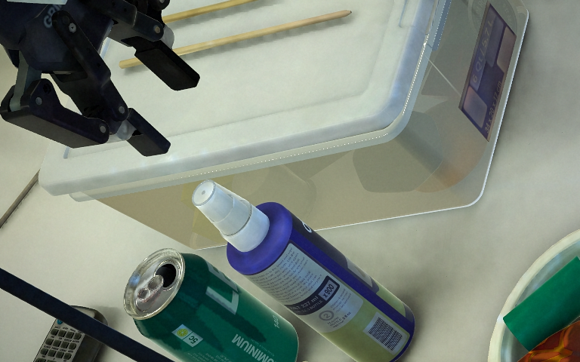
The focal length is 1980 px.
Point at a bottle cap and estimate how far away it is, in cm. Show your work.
Pixel: (219, 210)
Edge pixels: (200, 182), (244, 226)
Span in the image = √((244 - 200)² + (226 - 182)²) = 62 px
Real span ≈ 3.8 cm
Depth = focal length · real span / span in the image = 1980 · 3.8 / 62 = 121.4 cm
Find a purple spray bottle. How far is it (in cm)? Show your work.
Pixel: (297, 274)
Edge pixels: (294, 314), (342, 254)
Span in the image = √((342 - 294)² + (314 - 254)²) = 77 px
Real span ≈ 5.0 cm
Depth = focal length · real span / span in the image = 1980 · 5.0 / 77 = 128.6 cm
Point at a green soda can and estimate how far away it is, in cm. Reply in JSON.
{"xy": [211, 315], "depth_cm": 130.7}
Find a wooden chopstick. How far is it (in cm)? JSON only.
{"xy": [328, 17], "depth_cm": 132.1}
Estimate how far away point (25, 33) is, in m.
1.080
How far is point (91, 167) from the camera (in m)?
1.407
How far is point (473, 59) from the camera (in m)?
1.329
